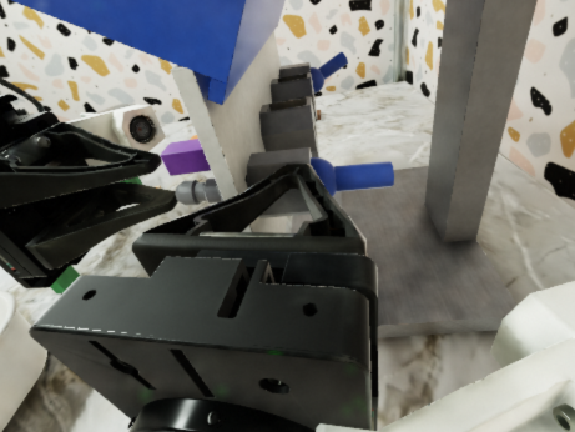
How far away from the viewer does the point at (403, 190) sit? Answer in mm.
Answer:
351 mm
Can you tell if the point at (81, 137) is closer to the camera than the point at (517, 324)? Yes or no?
Answer:
No
Estimate how far the point at (81, 137) lies from the point at (225, 360) in the physical scene. Answer in mm.
Answer:
181 mm
How far away does the point at (225, 360) sit from the point where this was shot? Answer in mm.
Answer:
52 mm
How far apart, point to point, are the point at (296, 427) and the point at (566, 244)? Answer in mm.
Answer:
339 mm
